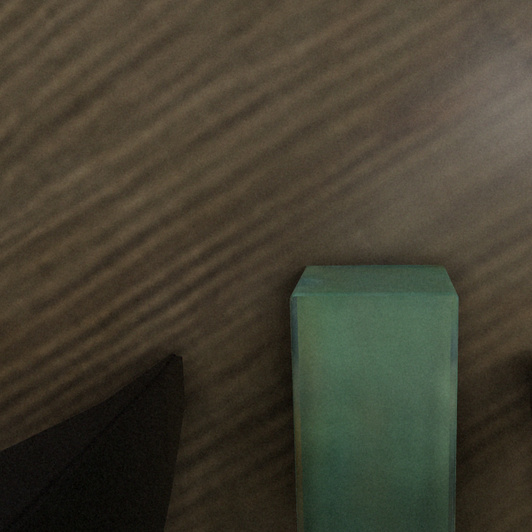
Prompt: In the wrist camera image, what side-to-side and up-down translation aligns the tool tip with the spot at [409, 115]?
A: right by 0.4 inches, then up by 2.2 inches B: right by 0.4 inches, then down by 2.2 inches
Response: A

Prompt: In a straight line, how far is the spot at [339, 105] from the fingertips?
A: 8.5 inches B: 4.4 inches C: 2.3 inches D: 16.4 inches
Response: C

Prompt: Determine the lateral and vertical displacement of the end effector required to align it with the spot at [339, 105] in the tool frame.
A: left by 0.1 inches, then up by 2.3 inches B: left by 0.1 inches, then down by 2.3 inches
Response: A

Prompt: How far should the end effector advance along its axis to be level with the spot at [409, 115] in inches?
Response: 0.2 inches

